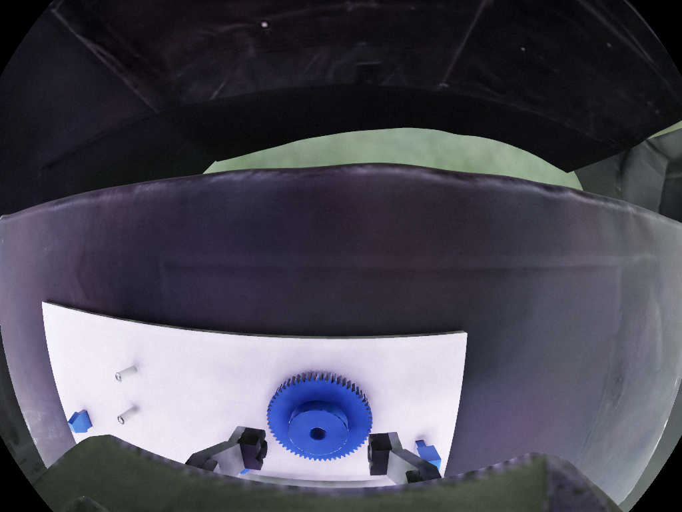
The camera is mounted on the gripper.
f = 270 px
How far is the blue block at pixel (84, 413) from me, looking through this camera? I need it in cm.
13.5
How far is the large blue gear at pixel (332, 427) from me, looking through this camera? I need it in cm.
12.2
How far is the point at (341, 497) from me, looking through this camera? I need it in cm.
6.1
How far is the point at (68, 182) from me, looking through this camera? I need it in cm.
40.4
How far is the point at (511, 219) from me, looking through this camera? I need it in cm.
15.1
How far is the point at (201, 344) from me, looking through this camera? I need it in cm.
14.3
